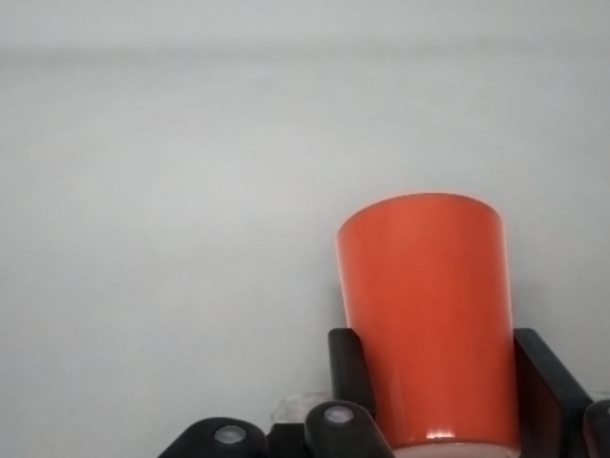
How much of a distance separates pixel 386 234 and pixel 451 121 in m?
0.09

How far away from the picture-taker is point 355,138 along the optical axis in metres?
0.24

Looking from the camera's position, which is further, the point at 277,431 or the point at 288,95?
the point at 288,95

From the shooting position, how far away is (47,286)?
0.20 metres

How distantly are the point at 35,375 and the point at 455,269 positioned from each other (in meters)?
0.11

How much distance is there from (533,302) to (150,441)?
4.28 inches

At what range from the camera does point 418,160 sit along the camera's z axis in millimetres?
231

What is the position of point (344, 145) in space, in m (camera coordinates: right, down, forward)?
(0.013, -0.027, 0.235)

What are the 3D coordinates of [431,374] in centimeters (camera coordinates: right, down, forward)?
(2.5, 2.9, 14.5)

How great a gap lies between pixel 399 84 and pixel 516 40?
0.162ft

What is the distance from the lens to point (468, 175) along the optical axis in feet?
0.75

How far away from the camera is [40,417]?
0.598 ft

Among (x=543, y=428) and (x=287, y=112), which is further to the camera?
(x=287, y=112)

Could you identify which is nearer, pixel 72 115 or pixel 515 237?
pixel 515 237

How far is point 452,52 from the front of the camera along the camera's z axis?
10.25 inches

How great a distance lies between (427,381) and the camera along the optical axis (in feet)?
0.47

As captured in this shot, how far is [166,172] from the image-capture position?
22.9 centimetres

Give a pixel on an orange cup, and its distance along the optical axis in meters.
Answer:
(431, 350), 0.147 meters
